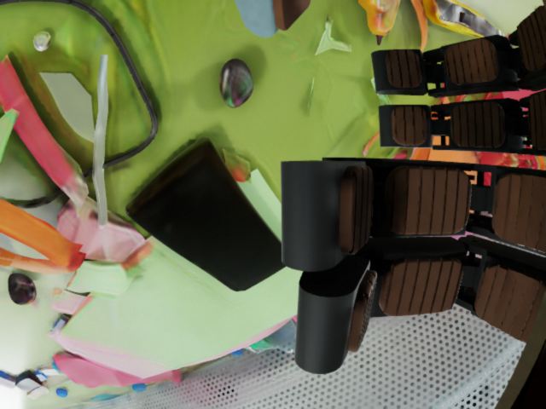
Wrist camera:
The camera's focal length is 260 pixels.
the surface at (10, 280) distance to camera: 16.2 centimetres.
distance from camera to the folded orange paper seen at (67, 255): 14.7 centimetres.
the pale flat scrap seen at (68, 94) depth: 11.8 centimetres.
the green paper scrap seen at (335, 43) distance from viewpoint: 16.0 centimetres.
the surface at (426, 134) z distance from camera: 9.9 centimetres.
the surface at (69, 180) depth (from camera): 14.4 centimetres.
